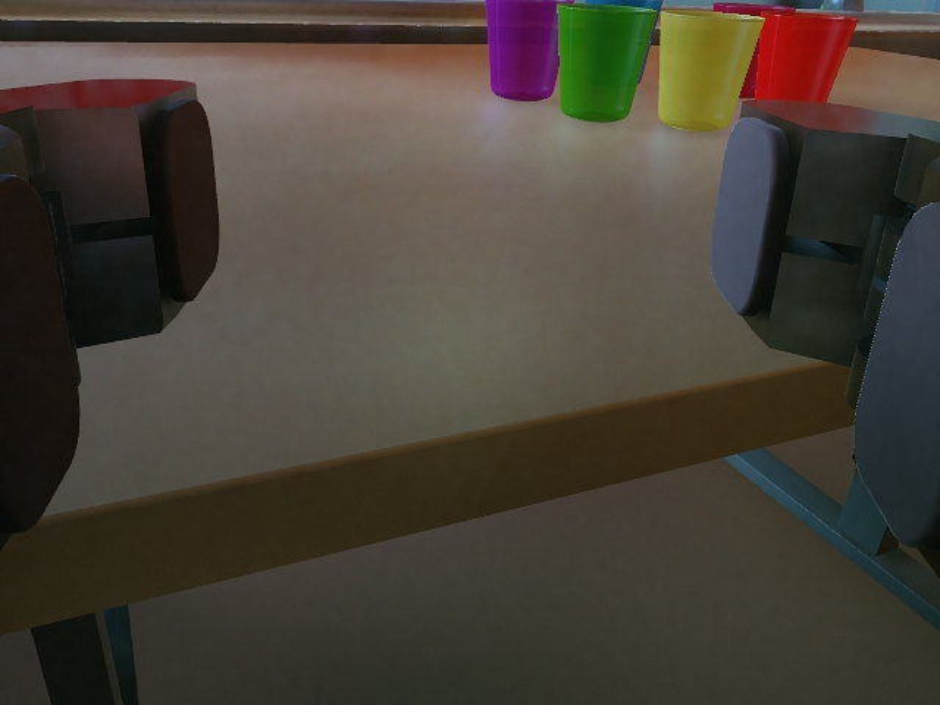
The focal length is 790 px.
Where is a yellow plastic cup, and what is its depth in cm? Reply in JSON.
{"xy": [702, 63], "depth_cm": 59.0}
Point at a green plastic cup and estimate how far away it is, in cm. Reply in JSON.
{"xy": [619, 50], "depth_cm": 60.0}
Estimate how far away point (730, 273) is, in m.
0.134
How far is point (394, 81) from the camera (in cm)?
77.6
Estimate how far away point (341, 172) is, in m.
0.460
